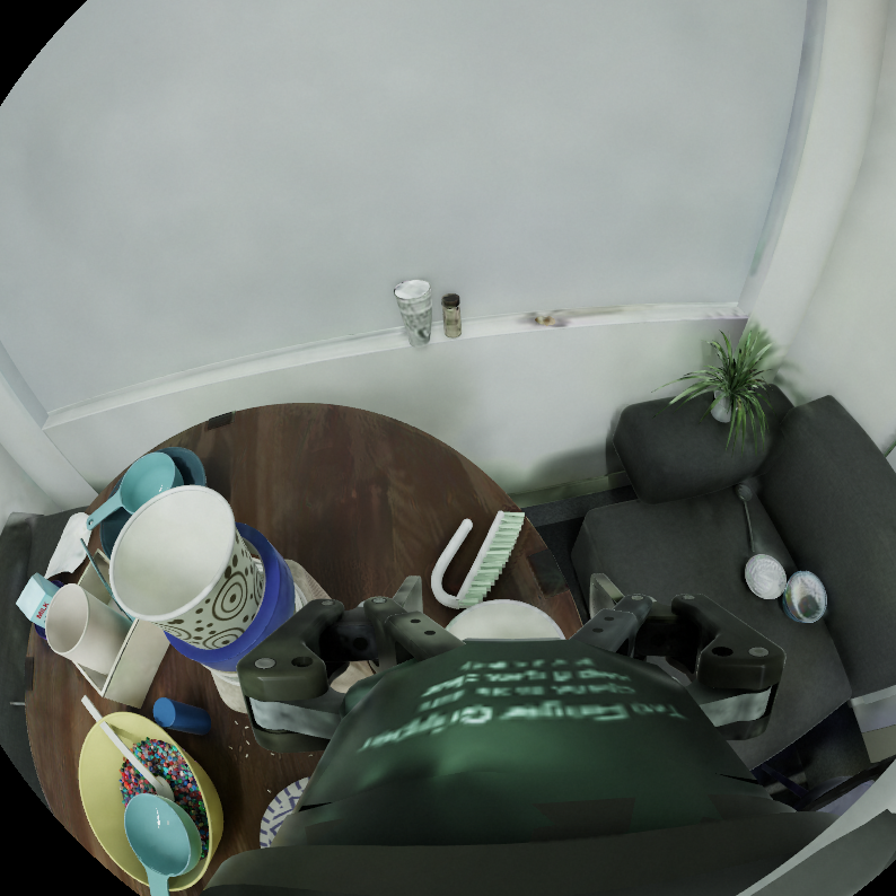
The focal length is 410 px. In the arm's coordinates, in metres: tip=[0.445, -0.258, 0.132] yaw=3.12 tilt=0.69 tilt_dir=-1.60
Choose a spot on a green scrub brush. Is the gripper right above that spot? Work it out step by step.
Green scrub brush: pixel (489, 561)
Spot straight below the gripper: (499, 661)
Gap right in the image: about -0.010 m
Gap up in the image: about 0.098 m
Image right, in the arm's axes = (cos(yaw), sin(yaw)) = (cos(3.12), sin(3.12)) = (-1.000, 0.022)
Image up, in the arm's axes = (-sin(yaw), cos(yaw)) = (-0.022, -1.000)
Move = gap right * image right + gap up * image up = -0.010 * (-1.000, 0.022) + 0.098 * (-0.022, -1.000) = (0.008, -0.098) m
Target = tip + move = (0.445, -0.258) + (0.008, -0.098) = (0.453, -0.356) m
Distance to move = sqrt(0.008^2 + (-0.098)^2) = 0.098 m
Lined up (within 0.02 m)? 0.098 >= 0.02, so no
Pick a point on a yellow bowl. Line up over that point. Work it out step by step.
Yellow bowl: pixel (147, 727)
Spot straight below the gripper: (499, 661)
Gap right in the image: about -0.323 m
Gap up in the image: about -0.134 m
Image right, in the arm's axes = (cos(yaw), sin(yaw)) = (cos(3.12), sin(3.12)) = (-1.000, 0.022)
Image up, in the arm's axes = (-sin(yaw), cos(yaw)) = (-0.022, -1.000)
Move = gap right * image right + gap up * image up = -0.323 * (-1.000, 0.022) + (-0.134) * (-0.022, -1.000) = (0.326, 0.127) m
Target = tip + move = (0.445, -0.258) + (0.326, 0.127) = (0.771, -0.131) m
Distance to move = sqrt(0.326^2 + 0.127^2) = 0.350 m
Already lined up (within 0.02 m)? 0.350 >= 0.02, so no
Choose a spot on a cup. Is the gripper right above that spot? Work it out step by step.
Cup: pixel (200, 576)
Spot straight below the gripper: (499, 661)
Gap right in the image: about -0.206 m
Gap up in the image: about 0.003 m
Image right, in the arm's axes = (cos(yaw), sin(yaw)) = (cos(3.12), sin(3.12)) = (-1.000, 0.022)
Image up, in the arm's axes = (-sin(yaw), cos(yaw)) = (-0.022, -1.000)
Move = gap right * image right + gap up * image up = -0.206 * (-1.000, 0.022) + 0.003 * (-0.022, -1.000) = (0.206, -0.008) m
Target = tip + move = (0.445, -0.258) + (0.206, -0.008) = (0.651, -0.266) m
Distance to move = sqrt(0.206^2 + (-0.008)^2) = 0.206 m
Lined up (within 0.02 m)? 0.206 >= 0.02, so no
